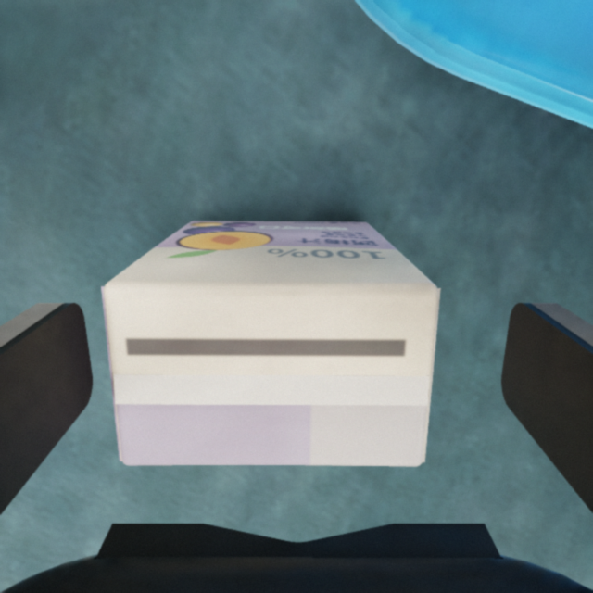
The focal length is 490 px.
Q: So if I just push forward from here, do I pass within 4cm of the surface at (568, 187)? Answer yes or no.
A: no
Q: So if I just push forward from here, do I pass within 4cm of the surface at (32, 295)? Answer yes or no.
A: no
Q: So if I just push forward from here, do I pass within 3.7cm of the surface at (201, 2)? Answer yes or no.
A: no
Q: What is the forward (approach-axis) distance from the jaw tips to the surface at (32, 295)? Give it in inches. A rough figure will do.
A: Ignoring sideways offset, the surface at (32, 295) is ahead of the fingertips along the approach axis by 3in.
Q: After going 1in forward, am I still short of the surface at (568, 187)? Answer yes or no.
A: yes
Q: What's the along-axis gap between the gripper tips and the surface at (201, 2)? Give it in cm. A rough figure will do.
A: Depth-wise, along the approach, the surface at (201, 2) lies in front of the fingers by 8cm.
